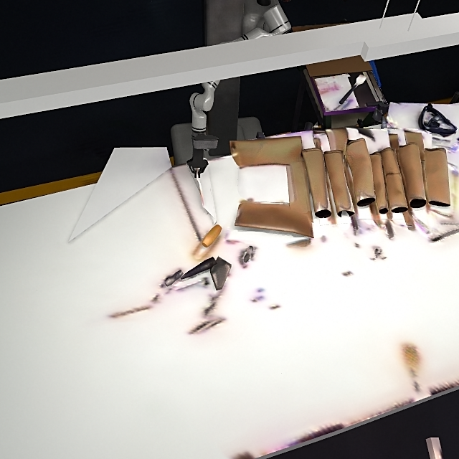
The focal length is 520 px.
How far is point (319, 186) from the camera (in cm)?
225.6
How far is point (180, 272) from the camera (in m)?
2.042
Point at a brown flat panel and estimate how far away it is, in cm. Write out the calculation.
Position in the image: (255, 211)
Edges: (237, 211), (311, 223)
Apparent size = √((311 - 237)² + (223 - 211)²) = 75 px
Real size ≈ 32.3 cm
Depth = focal length × real size / apparent size = 520 × 32.3 / 75 = 223.9 cm
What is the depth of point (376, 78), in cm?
290.0
